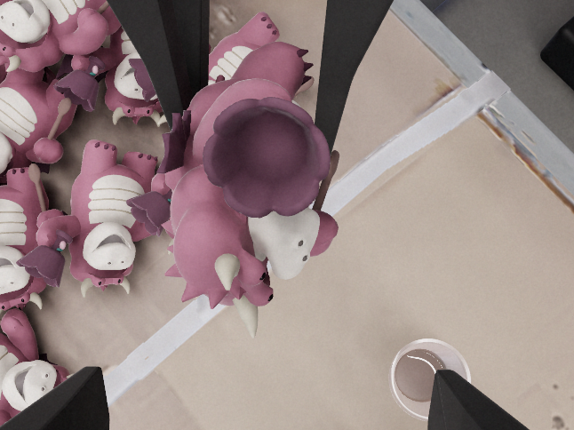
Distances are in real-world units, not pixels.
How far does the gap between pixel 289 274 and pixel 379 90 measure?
0.23 metres

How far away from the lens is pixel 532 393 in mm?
331

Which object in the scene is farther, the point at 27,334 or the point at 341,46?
the point at 27,334

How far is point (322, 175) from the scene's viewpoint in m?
0.12

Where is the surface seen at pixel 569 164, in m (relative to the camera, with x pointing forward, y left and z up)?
(0.353, -0.153, 0.027)

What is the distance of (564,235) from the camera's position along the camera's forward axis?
13.51 inches

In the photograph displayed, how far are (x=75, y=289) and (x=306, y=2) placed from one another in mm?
211

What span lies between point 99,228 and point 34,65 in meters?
0.09

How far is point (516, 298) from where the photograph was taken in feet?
1.11

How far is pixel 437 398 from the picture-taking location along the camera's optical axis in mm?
110

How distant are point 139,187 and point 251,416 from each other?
13.4cm

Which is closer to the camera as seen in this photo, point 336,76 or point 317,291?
point 336,76

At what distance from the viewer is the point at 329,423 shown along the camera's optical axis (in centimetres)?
33.3

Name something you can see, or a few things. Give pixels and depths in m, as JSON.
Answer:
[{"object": "finished dragon", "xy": [239, 197], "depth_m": 0.120}]

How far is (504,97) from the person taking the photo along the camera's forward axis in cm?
36.1

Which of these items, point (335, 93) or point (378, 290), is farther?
point (378, 290)

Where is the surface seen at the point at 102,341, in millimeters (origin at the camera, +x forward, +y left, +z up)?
(348, 102, -70)

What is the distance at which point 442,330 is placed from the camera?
33.8 cm
